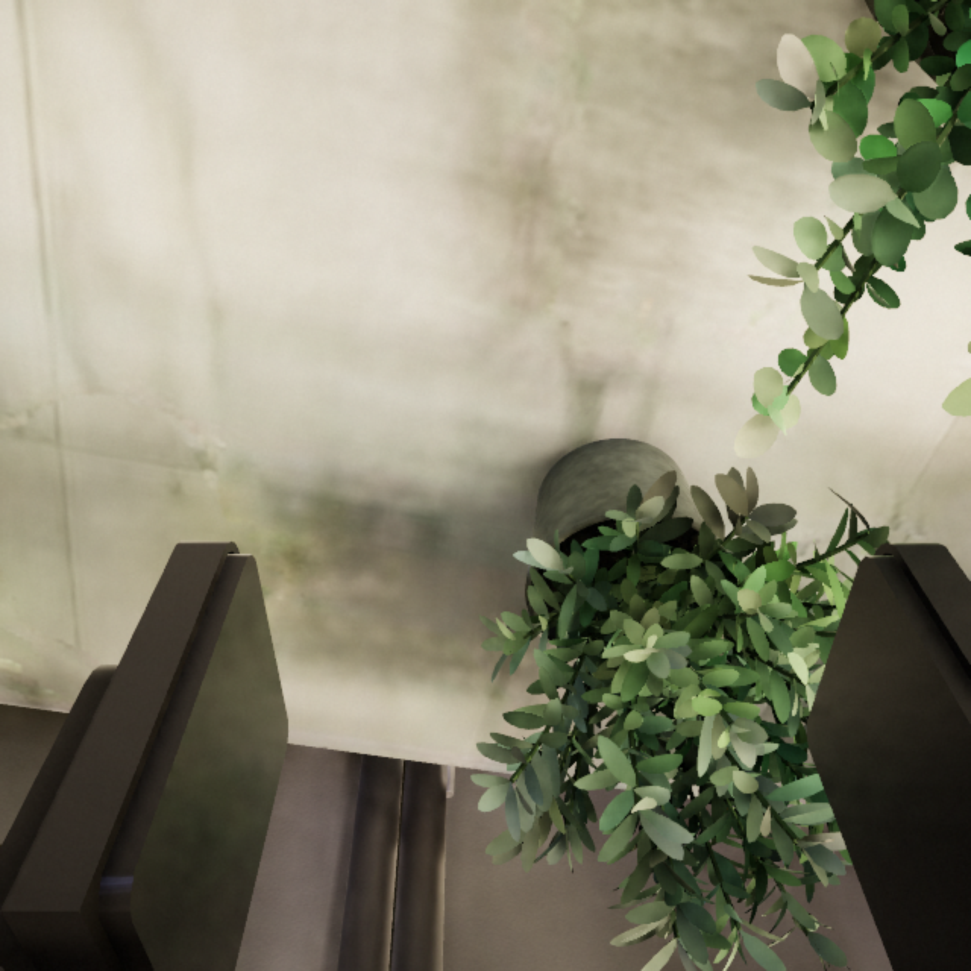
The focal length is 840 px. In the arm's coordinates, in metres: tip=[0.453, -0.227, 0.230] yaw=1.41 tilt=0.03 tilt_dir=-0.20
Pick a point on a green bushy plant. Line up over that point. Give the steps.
Green bushy plant: at (628, 577)
Spot straight below the gripper: (511, 164)
Error right in the image ≈ 0.033 m
Error up in the image ≈ -0.091 m
Image right, in the arm's axes = (cos(yaw), sin(yaw)) = (cos(1.41), sin(1.41)) = (0.160, 0.987)
Image up, in the arm's axes = (-sin(yaw), cos(yaw)) = (-0.987, 0.160)
Move = error right × image right + error up × image up = 0.033 × (0.160, 0.987) + (-0.091) × (-0.987, 0.160) = (0.095, 0.018) m
Target = tip + move = (0.453, -0.227) + (0.095, 0.018) = (0.548, -0.209) m
Distance to move = √(0.095² + 0.018²) = 0.097 m
Lined up before moving (within 0.02 m)? 0.097 ≥ 0.02, so no
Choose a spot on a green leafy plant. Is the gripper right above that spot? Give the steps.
Green leafy plant: at (914, 164)
Spot straight below the gripper: (511, 164)
Error right in the image ≈ 0.057 m
Error up in the image ≈ 0.034 m
Image right, in the arm's axes = (cos(yaw), sin(yaw)) = (cos(1.41), sin(1.41)) = (0.160, 0.987)
Image up, in the arm's axes = (-sin(yaw), cos(yaw)) = (-0.987, 0.160)
Move = error right × image right + error up × image up = 0.057 × (0.160, 0.987) + 0.034 × (-0.987, 0.160) = (-0.024, 0.062) m
Target = tip + move = (0.453, -0.227) + (-0.024, 0.062) = (0.429, -0.165) m
Distance to move = √((-0.024)² + 0.062²) = 0.066 m
Lined up (within 0.02 m)? 0.066 ≥ 0.02, so no
